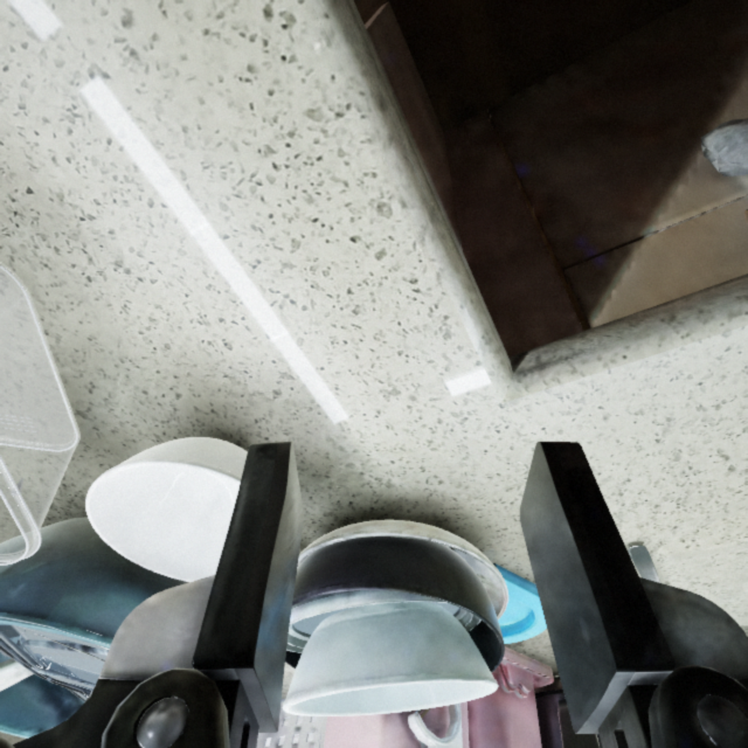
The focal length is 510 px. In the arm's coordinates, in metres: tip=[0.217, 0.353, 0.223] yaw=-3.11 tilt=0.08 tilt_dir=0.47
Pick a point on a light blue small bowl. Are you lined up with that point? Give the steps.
Light blue small bowl: pixel (380, 649)
Going straight down, the gripper lands at: (416, 173)
Gap right in the image: about -0.008 m
Gap up in the image: about -0.256 m
Image right, in the arm's axes = (cos(yaw), sin(yaw)) = (cos(-3.11), sin(-3.11)) = (-1.000, -0.032)
Image up, in the arm's axes = (-sin(yaw), cos(yaw)) = (0.032, -1.000)
Move = gap right * image right + gap up * image up = -0.008 * (-1.000, -0.032) + (-0.256) * (0.032, -1.000) = (0.000, 0.256) m
New position = tip + move = (0.217, 0.353) + (0.000, 0.256) = (0.217, 0.609) m
Distance to move = sqrt(0.000^2 + 0.256^2) = 0.256 m
Lined up (within 0.02 m)? 0.256 >= 0.02, so no
